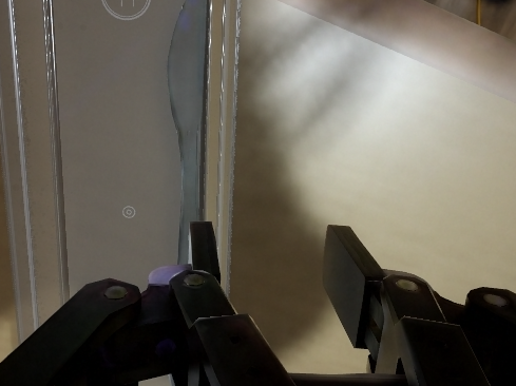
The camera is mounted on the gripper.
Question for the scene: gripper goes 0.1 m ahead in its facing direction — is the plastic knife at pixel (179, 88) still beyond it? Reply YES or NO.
NO
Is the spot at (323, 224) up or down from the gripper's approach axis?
down
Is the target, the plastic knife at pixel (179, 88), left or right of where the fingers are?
left
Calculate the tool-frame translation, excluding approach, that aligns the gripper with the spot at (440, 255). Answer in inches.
right: 4.0, down: 1.6
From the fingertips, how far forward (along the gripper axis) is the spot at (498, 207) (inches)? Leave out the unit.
2.9
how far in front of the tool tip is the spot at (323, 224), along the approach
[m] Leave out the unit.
0.073
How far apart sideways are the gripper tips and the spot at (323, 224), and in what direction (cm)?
right: 4.1
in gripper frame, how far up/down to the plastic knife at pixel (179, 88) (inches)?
up: 1.8
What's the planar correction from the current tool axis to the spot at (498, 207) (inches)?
right: 5.0, down: 0.6
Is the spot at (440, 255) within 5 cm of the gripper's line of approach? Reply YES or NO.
NO
